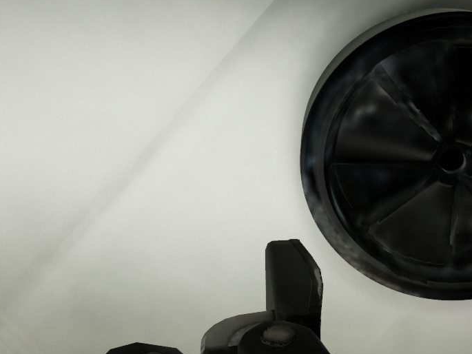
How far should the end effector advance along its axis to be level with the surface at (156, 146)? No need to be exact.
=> 11 centimetres
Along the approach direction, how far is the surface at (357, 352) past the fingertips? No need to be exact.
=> 11 centimetres
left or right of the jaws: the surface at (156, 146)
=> left
